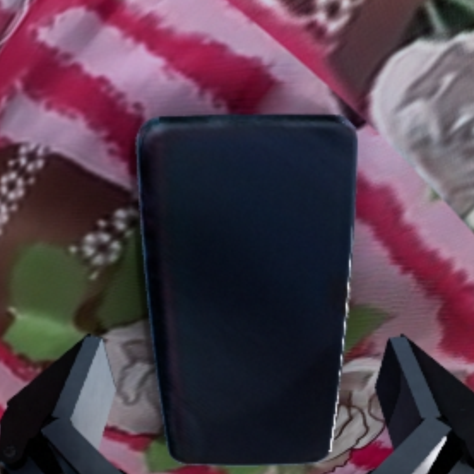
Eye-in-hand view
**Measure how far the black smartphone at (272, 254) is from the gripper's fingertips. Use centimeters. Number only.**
3.4

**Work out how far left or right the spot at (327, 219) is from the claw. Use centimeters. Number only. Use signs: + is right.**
+2.9

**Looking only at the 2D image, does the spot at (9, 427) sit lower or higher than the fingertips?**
lower

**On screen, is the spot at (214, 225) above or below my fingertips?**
above

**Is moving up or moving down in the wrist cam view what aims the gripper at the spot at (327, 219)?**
up

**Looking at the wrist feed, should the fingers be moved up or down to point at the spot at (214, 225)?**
up

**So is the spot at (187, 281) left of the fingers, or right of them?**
left

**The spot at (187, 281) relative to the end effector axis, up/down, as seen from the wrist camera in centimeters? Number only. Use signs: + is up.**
+2.1

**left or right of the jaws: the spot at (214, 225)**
left

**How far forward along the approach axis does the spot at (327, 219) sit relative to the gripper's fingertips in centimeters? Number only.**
0.9

